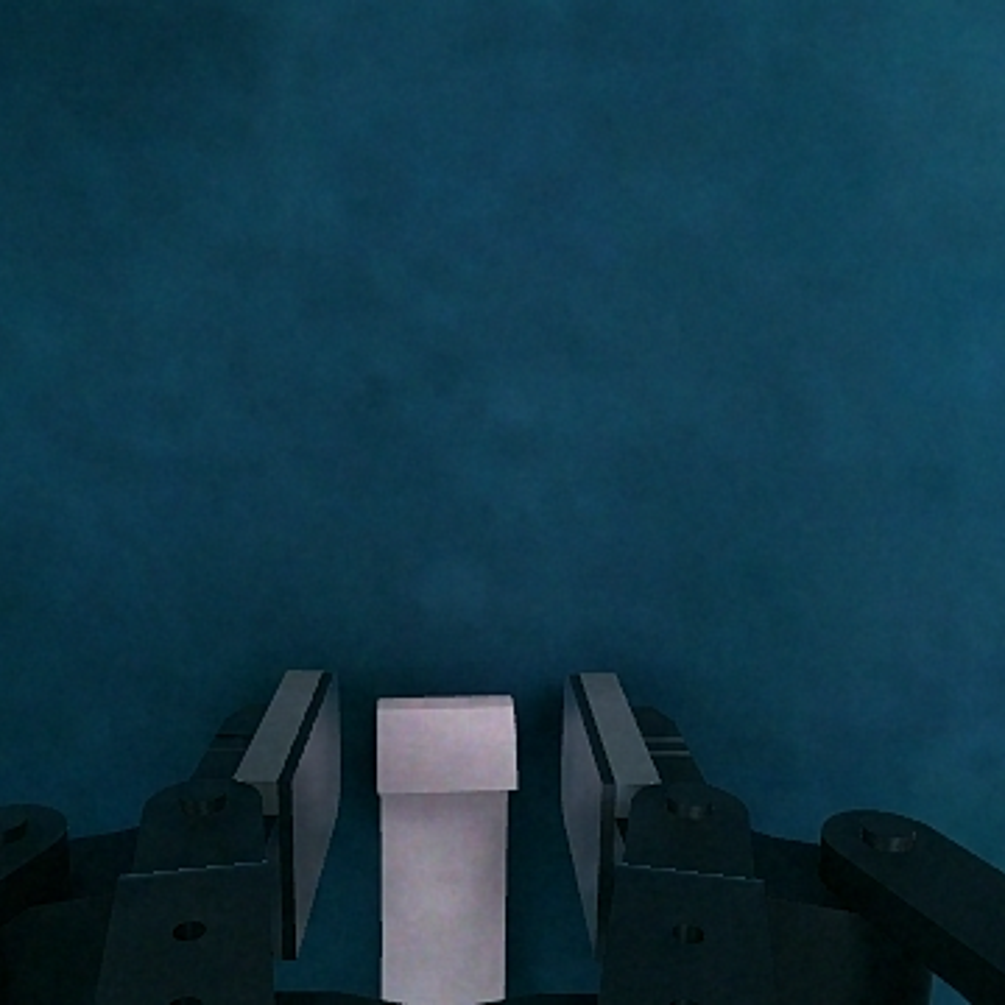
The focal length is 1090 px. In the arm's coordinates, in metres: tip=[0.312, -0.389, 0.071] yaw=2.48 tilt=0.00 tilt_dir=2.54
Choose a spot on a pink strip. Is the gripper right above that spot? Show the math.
Pink strip: at (431, 917)
Going straight down, the gripper lands at: (451, 727)
Gap right in the picture ≈ -0.002 m
Gap up in the picture ≈ -0.031 m
Picture right, in the arm's axes = (cos(yaw), sin(yaw)) = (cos(2.48), sin(2.48)) = (-0.789, 0.614)
Picture up, in the arm's axes = (-sin(yaw), cos(yaw)) = (-0.614, -0.789)
Move = gap right × picture right + gap up × picture up = -0.002 × (-0.789, 0.614) + (-0.031) × (-0.614, -0.789) = (0.021, 0.023) m
New position = tip + move = (0.312, -0.389) + (0.021, 0.023) = (0.333, -0.366) m
Length of the move = √(0.021² + 0.023²) = 0.031 m
Lined up (within 0.02 m)? 0.031 ≥ 0.02, so no
